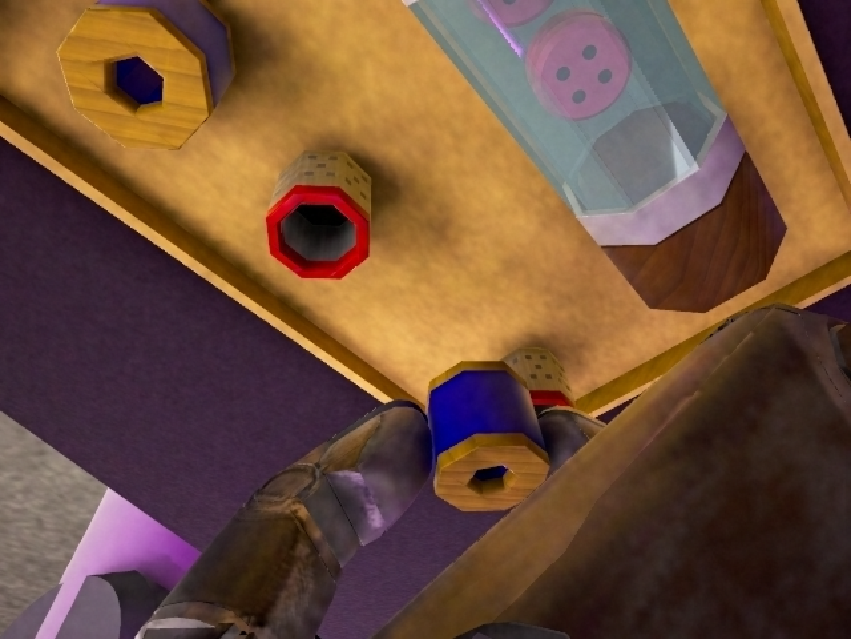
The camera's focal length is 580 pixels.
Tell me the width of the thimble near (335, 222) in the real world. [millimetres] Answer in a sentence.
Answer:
I'd say 19 mm.
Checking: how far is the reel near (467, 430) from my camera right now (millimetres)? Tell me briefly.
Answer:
About 107 mm from the camera.
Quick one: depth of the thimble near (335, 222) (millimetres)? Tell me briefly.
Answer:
Maybe 126 mm.
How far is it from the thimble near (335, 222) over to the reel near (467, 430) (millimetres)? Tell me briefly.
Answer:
Around 53 mm.
